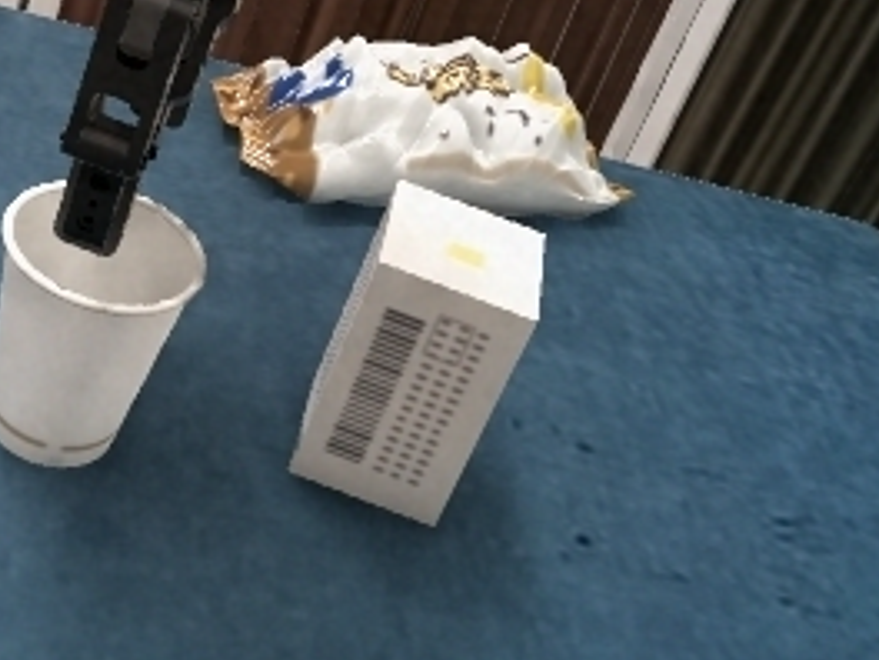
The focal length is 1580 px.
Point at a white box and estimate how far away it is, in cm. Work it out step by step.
Location: (394, 435)
Edge pixels: (362, 499), (485, 210)
Apparent span = sqrt((485 - 362)**2 + (499 - 210)**2) = 314 px
Physical span ~ 12.5 cm
Distance from the camera = focal length * physical span / apparent span = 1580 * 12.5 / 314 = 62.9 cm
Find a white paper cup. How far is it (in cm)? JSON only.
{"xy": [68, 381], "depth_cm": 56.5}
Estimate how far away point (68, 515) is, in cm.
57.6
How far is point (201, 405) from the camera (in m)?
0.65
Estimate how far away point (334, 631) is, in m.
0.57
